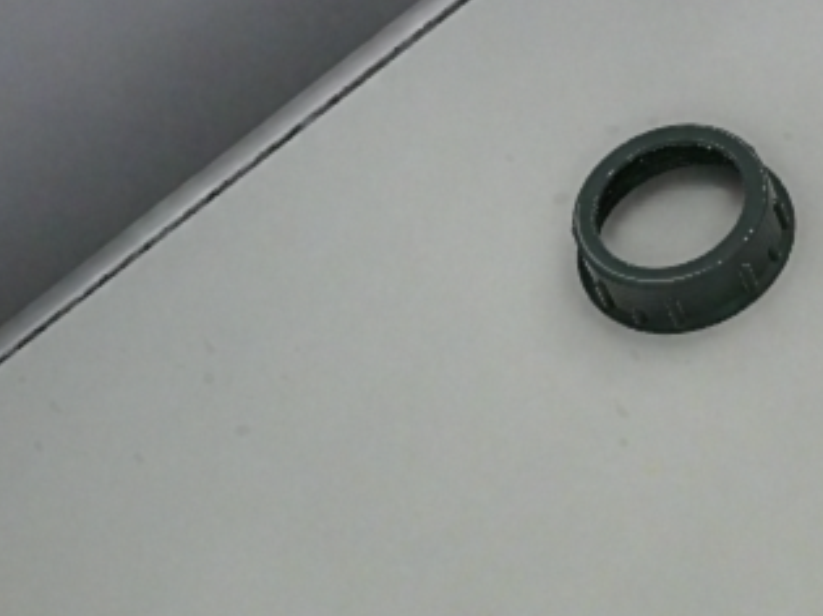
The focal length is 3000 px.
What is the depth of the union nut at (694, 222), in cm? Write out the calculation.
Actual size ≈ 6.9 cm
Edges: (577, 262), (788, 192)
Size in the image = √((788 − 577)² + (262 − 192)²) = 222 px
Depth = focal length × actual size ÷ size in the image = 3000 × 6.9 ÷ 222 = 93.2 cm
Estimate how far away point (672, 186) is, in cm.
93.9
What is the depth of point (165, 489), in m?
0.921
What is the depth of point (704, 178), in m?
0.937
